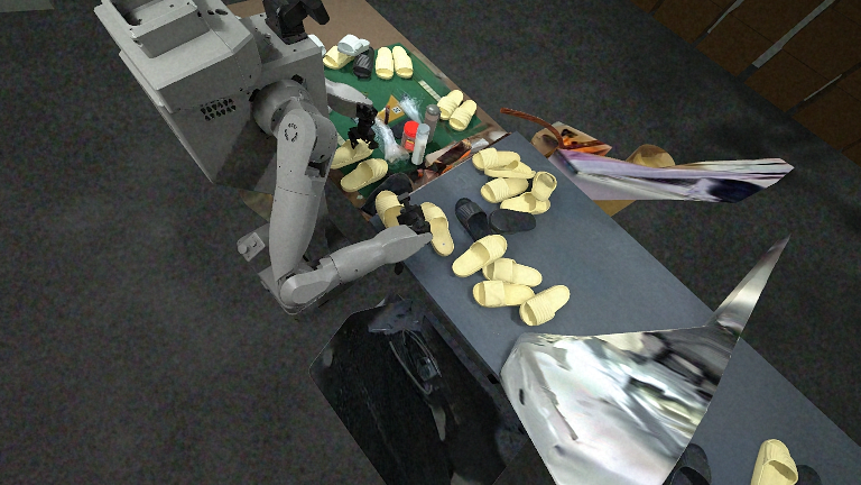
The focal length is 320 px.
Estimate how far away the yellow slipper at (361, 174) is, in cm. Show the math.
Physical span: about 25.7 cm
Edges: (340, 185), (386, 162)
Span in pixels = sqrt((386 - 340)^2 + (185 - 162)^2) = 51 px
Depth = focal length * physical span / span in pixels = 320 * 25.7 / 51 = 161.3 cm
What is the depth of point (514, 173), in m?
1.509
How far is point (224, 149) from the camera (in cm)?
83.0
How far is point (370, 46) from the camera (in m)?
1.927
